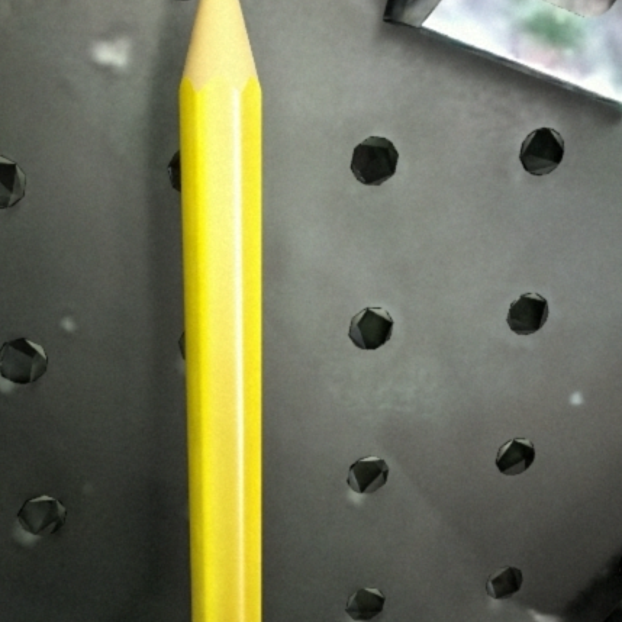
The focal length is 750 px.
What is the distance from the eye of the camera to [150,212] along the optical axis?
10.0cm

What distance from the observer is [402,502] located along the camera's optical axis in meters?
0.13

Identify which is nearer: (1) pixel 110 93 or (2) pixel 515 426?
(1) pixel 110 93

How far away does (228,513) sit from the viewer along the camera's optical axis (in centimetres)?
8.4

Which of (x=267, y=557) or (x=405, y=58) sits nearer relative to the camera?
(x=405, y=58)

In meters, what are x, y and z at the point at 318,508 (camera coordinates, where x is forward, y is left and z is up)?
(0.124, -0.001, -0.031)

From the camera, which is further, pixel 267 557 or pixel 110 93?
pixel 267 557

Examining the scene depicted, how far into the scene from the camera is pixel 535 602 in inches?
5.59

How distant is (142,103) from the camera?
0.10 meters

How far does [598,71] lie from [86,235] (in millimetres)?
72

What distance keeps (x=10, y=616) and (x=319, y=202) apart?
0.08m

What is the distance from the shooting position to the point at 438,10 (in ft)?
0.31

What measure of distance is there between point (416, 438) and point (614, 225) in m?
0.04

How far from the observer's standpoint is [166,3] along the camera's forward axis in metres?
0.09

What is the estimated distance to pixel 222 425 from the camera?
0.266 ft

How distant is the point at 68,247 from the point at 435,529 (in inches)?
3.02

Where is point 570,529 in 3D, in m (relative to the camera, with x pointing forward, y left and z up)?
(0.138, -0.045, -0.038)
